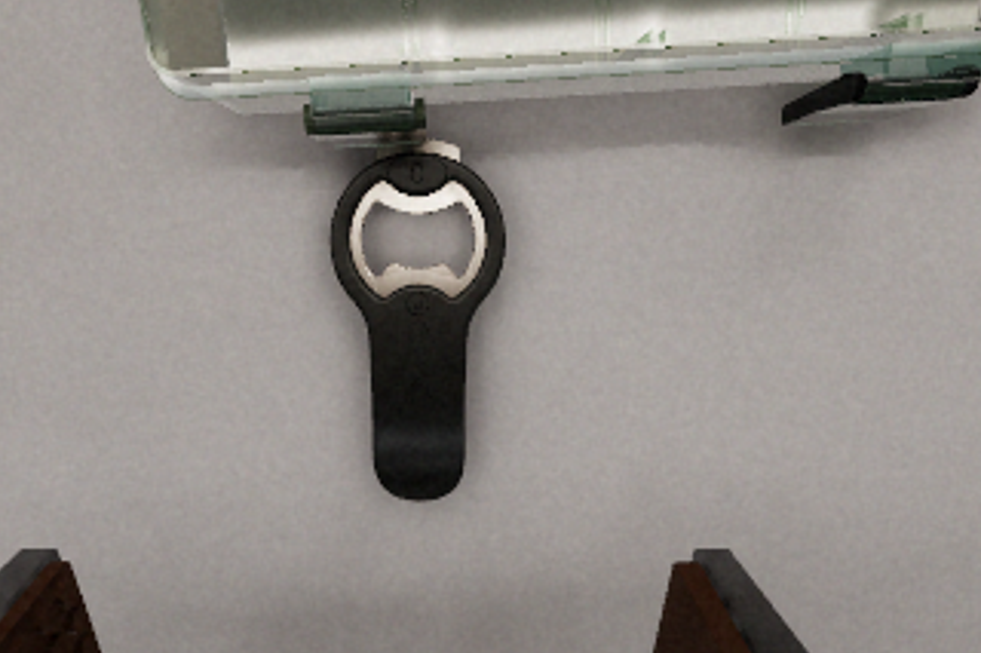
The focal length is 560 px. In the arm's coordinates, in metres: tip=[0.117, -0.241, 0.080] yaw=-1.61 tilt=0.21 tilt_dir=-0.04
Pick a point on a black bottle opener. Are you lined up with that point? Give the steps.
Black bottle opener: at (409, 305)
Going straight down, the gripper lands at: (406, 412)
Offset right in the image ≈ 0.001 m
Offset up in the image ≈ 0.028 m
Image right, in the arm's axes = (cos(yaw), sin(yaw)) = (cos(-1.61), sin(-1.61)) = (-0.039, -0.999)
Image up, in the arm's axes = (-sin(yaw), cos(yaw)) = (0.999, -0.039)
Move = offset right * image right + offset up * image up = 0.001 * (-0.039, -0.999) + 0.028 * (0.999, -0.039) = (0.028, -0.002) m
Target = tip + move = (0.117, -0.241) + (0.028, -0.002) = (0.145, -0.243) m
Distance to move = sqrt(0.028^2 + (-0.002)^2) = 0.028 m
Lined up (within 0.02 m)? 0.028 >= 0.02, so no
